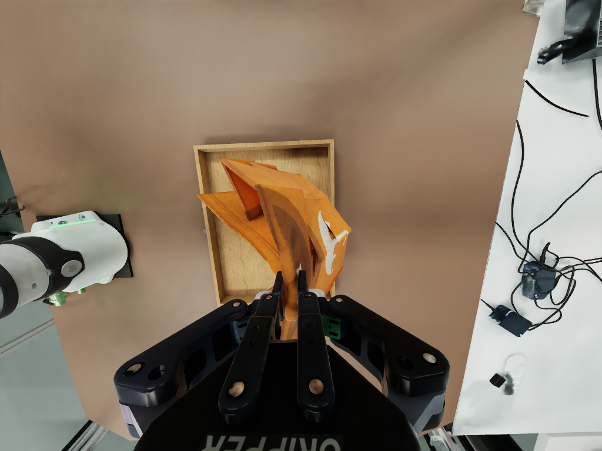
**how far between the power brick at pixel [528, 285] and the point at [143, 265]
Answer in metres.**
1.014 meters

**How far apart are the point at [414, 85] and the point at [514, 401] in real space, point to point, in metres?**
0.989 meters

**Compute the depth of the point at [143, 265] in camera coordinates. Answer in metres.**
0.498 meters

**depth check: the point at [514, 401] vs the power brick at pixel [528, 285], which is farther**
The point at [514, 401]

